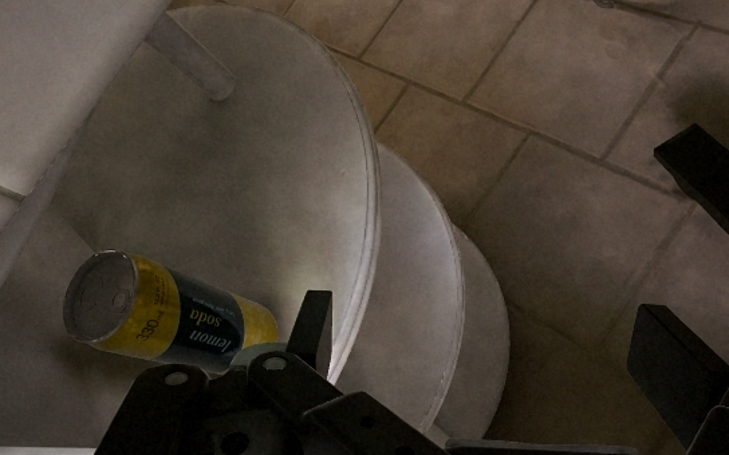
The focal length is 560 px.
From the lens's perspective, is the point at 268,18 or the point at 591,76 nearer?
the point at 268,18

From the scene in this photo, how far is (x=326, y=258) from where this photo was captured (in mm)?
433

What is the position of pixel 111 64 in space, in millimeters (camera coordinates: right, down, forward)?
(-77, -50, 174)

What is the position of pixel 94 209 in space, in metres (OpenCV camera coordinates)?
(-0.270, -0.018, 0.568)

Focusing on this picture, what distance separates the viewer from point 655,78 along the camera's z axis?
3.298ft

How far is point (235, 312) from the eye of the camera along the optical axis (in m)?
0.375

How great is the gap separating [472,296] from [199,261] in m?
0.555

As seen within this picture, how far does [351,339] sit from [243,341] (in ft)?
0.265

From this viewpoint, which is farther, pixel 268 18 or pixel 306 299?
pixel 268 18

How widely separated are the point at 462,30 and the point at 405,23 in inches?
5.83

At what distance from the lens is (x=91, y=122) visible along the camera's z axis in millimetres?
622

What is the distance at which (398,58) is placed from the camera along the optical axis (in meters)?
1.275

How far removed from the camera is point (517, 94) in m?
1.112

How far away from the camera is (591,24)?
1.099 metres

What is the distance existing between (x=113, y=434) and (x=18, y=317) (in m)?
0.286

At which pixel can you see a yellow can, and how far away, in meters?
(178, 311), 0.327 meters

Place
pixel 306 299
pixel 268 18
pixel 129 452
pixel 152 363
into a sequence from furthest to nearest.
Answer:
pixel 268 18
pixel 152 363
pixel 306 299
pixel 129 452

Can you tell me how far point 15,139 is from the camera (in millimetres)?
164
